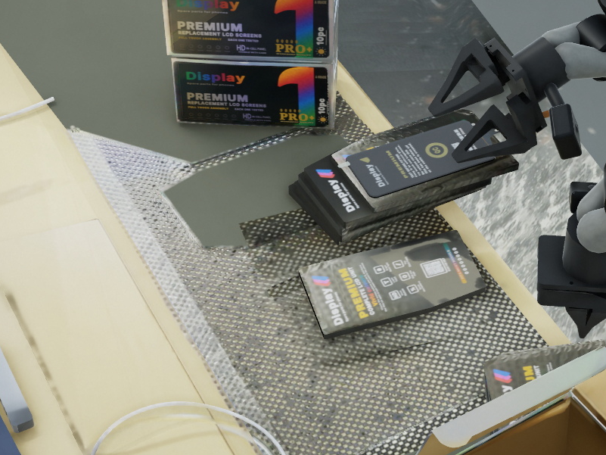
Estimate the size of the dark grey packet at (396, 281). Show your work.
Physical span ~ 18.7 cm
Opposite edges: (310, 304), (474, 261)
Span in the image = sqrt((474 - 310)**2 + (304 - 261)**2) = 170 px
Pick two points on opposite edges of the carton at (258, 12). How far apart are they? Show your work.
Physical span ~ 19.4 cm
Opposite edges: (163, 12), (338, 12)
Span in the image = 338 - 163 = 175 px
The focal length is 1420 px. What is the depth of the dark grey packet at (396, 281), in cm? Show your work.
Depth = focal length * physical span / span in the image = 1420 * 18.7 / 170 = 156.2 cm
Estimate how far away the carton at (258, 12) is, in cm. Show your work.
Depth = focal length * physical span / span in the image = 1420 * 19.4 / 175 = 157.4 cm
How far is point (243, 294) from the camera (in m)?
1.510
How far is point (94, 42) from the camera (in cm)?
179.6
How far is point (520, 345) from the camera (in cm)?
147.1
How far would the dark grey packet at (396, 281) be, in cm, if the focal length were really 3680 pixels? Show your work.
Depth = focal length * physical span / span in the image = 3680 * 18.7 / 170 = 404.8 cm
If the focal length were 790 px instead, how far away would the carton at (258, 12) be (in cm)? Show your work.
Depth = focal length * physical span / span in the image = 790 * 19.4 / 175 = 87.6 cm
